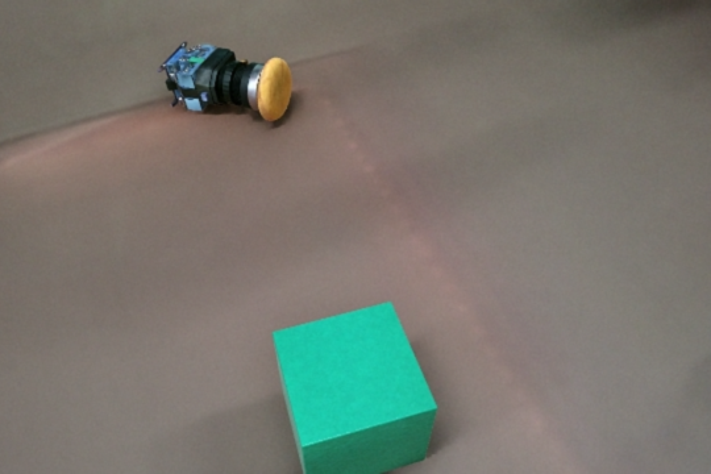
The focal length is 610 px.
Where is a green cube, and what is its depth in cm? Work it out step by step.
Pixel: (364, 400)
Endpoints: (288, 411), (423, 377)
Span in pixels = sqrt((423 - 288)^2 + (411 - 377)^2) = 139 px
True span: about 5.0 cm
Distance = focal length * true span / span in pixels = 610 * 5.0 / 139 = 21.9 cm
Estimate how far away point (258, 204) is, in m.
0.35
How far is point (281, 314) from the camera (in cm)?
30.0
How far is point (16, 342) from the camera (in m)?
0.29
